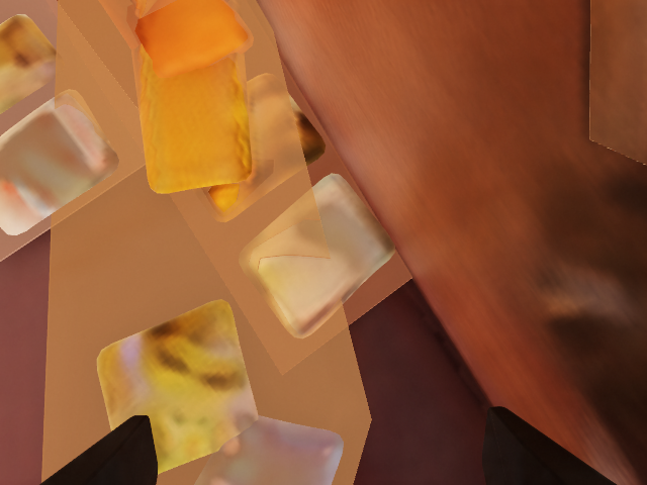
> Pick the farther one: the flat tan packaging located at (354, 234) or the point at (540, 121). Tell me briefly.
The flat tan packaging located at (354, 234) is further.
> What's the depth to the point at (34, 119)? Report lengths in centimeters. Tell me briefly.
It's roughly 15.8 cm from the lens.
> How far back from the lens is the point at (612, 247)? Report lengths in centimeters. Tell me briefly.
Its depth is about 7.3 cm.
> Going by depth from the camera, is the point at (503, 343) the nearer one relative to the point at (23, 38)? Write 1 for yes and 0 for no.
1
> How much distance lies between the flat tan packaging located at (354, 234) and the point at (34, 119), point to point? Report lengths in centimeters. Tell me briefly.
Estimated: 9.5 cm.
